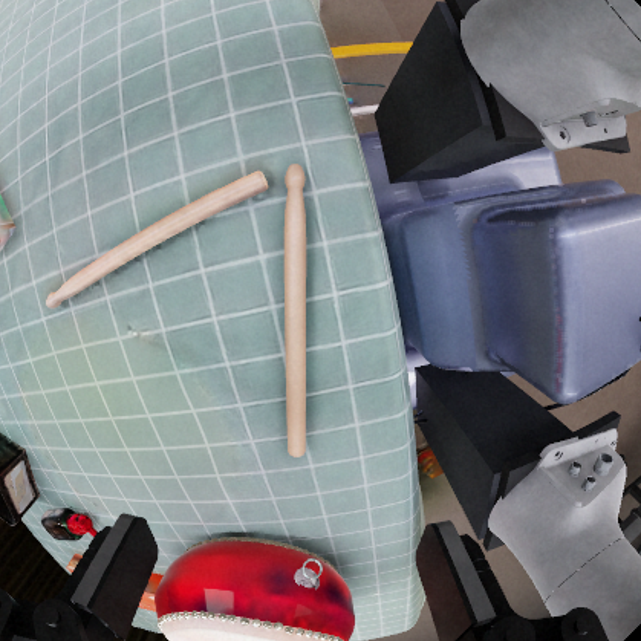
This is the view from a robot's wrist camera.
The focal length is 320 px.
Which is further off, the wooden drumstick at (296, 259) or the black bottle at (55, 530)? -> the black bottle
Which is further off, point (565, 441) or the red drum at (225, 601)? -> point (565, 441)
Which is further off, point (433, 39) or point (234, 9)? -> point (433, 39)
